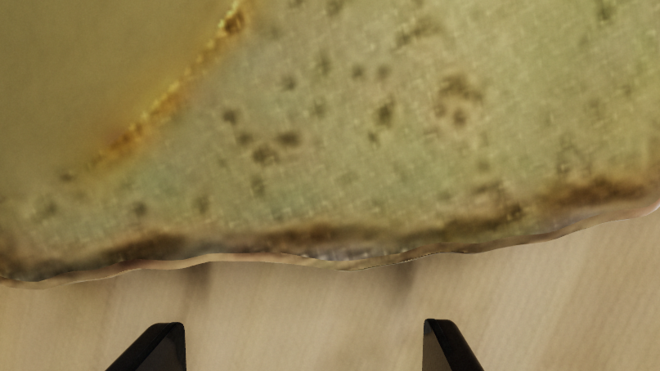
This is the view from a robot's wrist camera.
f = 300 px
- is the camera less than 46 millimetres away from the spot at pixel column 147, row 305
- no
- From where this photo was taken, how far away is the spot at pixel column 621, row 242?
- ~87 millimetres
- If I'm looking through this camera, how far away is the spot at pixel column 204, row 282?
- ~93 millimetres
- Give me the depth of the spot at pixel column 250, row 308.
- ~94 millimetres
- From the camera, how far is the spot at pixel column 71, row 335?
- ~97 millimetres
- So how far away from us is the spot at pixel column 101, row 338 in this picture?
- ~97 millimetres
